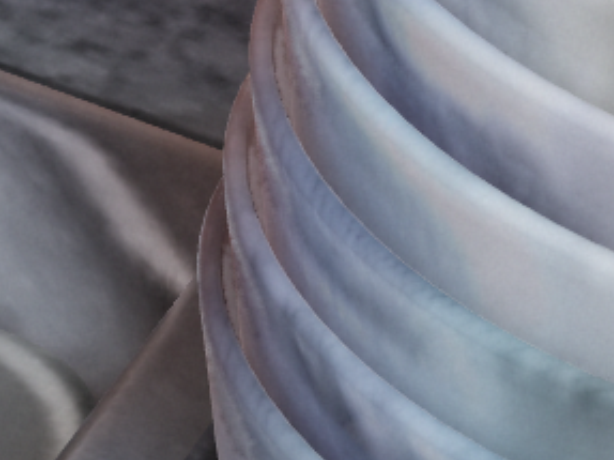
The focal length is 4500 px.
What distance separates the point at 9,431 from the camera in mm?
608

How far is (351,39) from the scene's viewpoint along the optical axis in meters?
0.46

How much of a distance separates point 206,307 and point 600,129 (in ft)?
0.25

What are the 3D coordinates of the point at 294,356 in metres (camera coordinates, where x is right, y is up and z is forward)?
(-0.001, -0.013, 0.470)

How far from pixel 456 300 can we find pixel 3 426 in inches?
6.70

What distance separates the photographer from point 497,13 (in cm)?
43.4

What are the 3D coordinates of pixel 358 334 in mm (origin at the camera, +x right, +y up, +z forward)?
(5, -11, 463)

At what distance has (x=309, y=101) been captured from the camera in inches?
18.31

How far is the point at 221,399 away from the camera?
48.9 centimetres

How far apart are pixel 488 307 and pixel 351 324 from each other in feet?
0.07

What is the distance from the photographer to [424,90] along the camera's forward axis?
44.4 centimetres

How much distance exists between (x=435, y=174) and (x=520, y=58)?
0.02m

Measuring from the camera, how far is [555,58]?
43.1 centimetres

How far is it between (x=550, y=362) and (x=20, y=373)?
18.7cm

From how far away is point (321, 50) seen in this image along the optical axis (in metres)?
0.46

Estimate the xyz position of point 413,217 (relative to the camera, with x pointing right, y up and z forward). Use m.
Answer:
(0.011, 0.001, 0.450)

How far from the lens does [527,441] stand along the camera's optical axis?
17.76 inches
